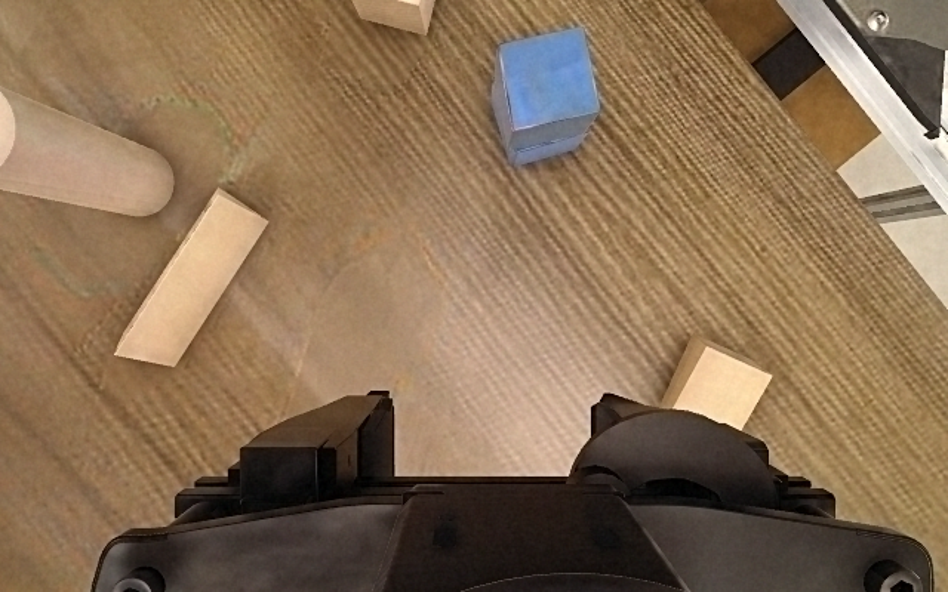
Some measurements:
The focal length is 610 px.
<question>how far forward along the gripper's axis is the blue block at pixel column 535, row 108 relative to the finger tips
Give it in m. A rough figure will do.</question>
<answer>around 0.06 m</answer>
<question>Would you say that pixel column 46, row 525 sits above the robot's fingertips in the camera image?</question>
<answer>no</answer>
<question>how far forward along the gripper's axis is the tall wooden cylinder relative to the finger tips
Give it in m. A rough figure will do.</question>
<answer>around 0.06 m</answer>
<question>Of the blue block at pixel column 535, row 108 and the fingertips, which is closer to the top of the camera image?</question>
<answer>the blue block at pixel column 535, row 108</answer>
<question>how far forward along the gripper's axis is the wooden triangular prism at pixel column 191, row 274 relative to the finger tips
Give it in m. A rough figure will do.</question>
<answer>around 0.10 m</answer>
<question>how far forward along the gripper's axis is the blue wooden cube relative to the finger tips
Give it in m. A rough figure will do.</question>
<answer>around 0.10 m</answer>
